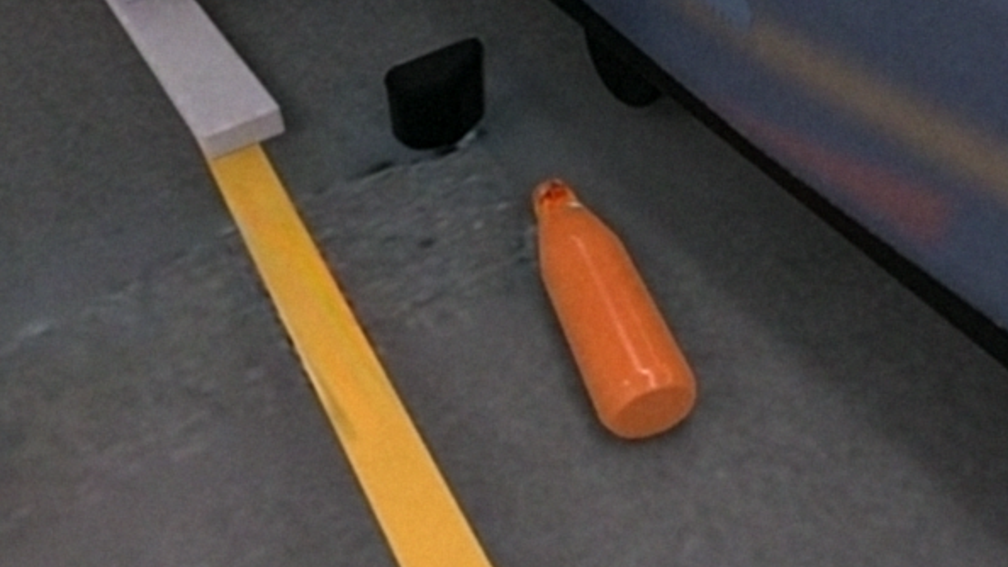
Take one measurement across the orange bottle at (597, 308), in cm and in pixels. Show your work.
True size ≈ 5.9 cm
Edges: (561, 327), (644, 285)
Apparent size = sqrt((644 - 561)^2 + (327 - 285)^2) = 93 px
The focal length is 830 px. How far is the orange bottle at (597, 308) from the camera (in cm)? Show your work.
Distance from the camera = focal length * true size / apparent size = 830 * 5.9 / 93 = 52.7 cm
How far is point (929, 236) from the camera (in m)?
0.42
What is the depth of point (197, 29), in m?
0.79
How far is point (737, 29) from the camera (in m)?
0.47
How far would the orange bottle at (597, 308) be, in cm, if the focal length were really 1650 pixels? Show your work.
Distance from the camera = focal length * true size / apparent size = 1650 * 5.9 / 93 = 104.7 cm
